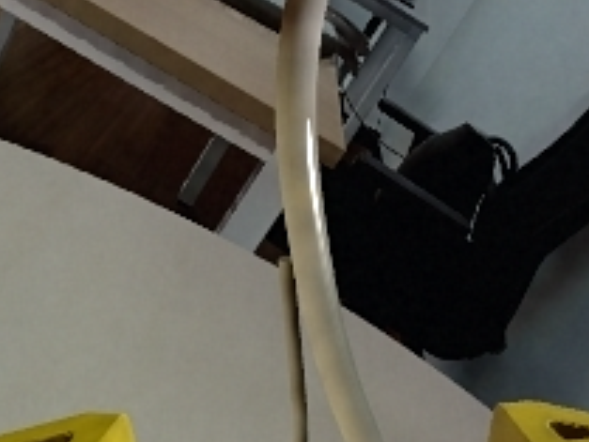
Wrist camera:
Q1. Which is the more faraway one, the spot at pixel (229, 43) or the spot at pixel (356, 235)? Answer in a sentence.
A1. Between the spot at pixel (356, 235) and the spot at pixel (229, 43), the one that lies farther from the camera is the spot at pixel (356, 235).

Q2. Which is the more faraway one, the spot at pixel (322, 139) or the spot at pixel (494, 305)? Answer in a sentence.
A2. Between the spot at pixel (494, 305) and the spot at pixel (322, 139), the one that lies farther from the camera is the spot at pixel (494, 305).

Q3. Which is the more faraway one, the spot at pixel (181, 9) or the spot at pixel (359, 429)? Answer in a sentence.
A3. Between the spot at pixel (359, 429) and the spot at pixel (181, 9), the one that lies farther from the camera is the spot at pixel (181, 9).

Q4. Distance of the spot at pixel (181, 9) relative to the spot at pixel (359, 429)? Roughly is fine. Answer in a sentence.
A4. The straight-line distance between the spot at pixel (359, 429) and the spot at pixel (181, 9) is 91 centimetres.

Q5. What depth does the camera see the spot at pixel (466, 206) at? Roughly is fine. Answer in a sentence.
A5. The spot at pixel (466, 206) sits 151 centimetres from the camera.

